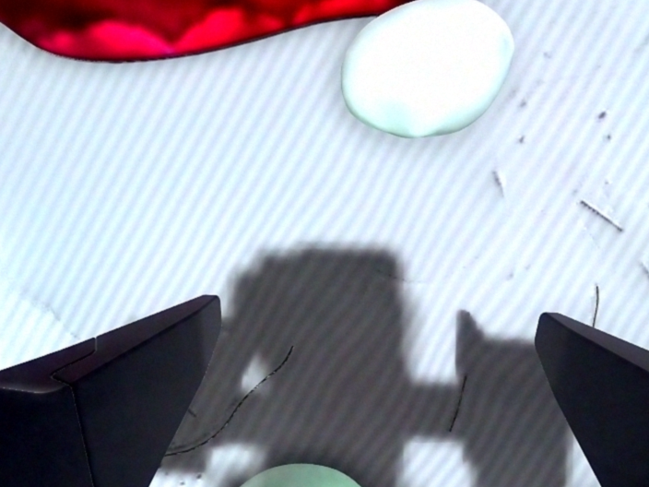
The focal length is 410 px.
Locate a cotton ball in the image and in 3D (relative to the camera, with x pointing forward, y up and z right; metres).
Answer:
(423, 41), at (0.136, 0.068, 0.034)

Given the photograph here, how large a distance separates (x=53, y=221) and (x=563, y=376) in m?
0.206

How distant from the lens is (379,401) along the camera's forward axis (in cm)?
18.0

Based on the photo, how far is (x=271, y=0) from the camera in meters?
0.165

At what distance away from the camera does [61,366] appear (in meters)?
0.066

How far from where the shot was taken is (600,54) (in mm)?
167

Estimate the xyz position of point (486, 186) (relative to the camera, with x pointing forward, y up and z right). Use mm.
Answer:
(173, 24, 70)

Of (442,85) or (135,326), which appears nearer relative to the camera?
(135,326)

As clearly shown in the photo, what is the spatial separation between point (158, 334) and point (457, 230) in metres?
0.132

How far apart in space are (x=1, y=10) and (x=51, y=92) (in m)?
0.035

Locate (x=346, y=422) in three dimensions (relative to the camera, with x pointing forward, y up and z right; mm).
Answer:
(182, -80, 10)

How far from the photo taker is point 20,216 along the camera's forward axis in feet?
0.623

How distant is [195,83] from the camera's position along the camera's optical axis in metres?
0.181

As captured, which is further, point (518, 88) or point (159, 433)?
point (518, 88)

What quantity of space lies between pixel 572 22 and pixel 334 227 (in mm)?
133

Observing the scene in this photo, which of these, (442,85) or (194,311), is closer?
(194,311)

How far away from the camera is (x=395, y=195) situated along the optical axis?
176mm

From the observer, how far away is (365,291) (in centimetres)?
17.9
